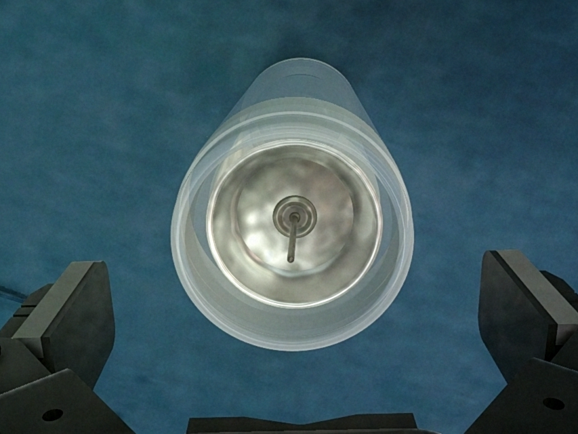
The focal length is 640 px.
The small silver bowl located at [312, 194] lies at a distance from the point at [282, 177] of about 1.0 centimetres.
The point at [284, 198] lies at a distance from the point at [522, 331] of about 7.8 centimetres.
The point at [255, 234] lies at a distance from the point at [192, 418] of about 9.7 centimetres.
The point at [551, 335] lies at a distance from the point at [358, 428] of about 4.4 centimetres.
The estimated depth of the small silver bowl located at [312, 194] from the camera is 17.9 centimetres.
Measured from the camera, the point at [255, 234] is 18.3 centimetres away.
